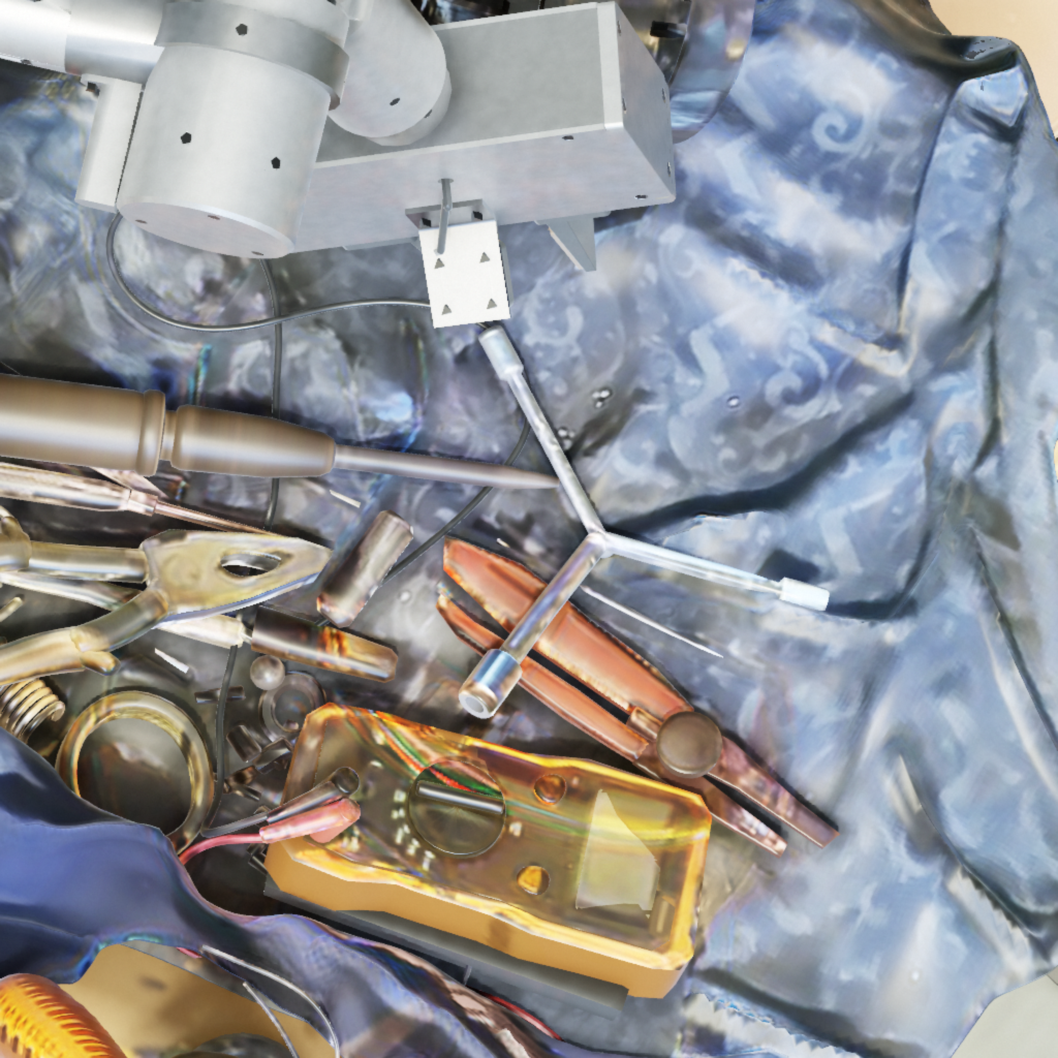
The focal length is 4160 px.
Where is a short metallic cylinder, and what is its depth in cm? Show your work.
Location: (373, 557)
Opposite edges: (327, 619), (402, 517)
Size in pixels = √((402 - 327)² + (619 - 517)²) = 127 px
Real size ≈ 4.7 cm
Distance = focal length · real size / size in pixels = 4160 · 4.7 / 127 = 154.0 cm
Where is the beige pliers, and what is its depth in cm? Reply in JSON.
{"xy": [176, 598], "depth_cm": 152.7}
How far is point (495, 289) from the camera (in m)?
1.420
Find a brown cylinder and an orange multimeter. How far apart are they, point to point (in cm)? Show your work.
Brown cylinder: at (333, 649), depth ≈ 154.3 cm
Orange multimeter: at (597, 898), depth ≈ 150.1 cm
Difference in the image plane ≈ 13.2 cm
Depth difference = 154.3 - 150.1 = 4.2 cm
Total distance = √(difference in the image plane² + depth difference²) = √(13.2² + 4.2²) = 13.9 cm
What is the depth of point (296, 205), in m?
1.210
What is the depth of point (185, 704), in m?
1.543
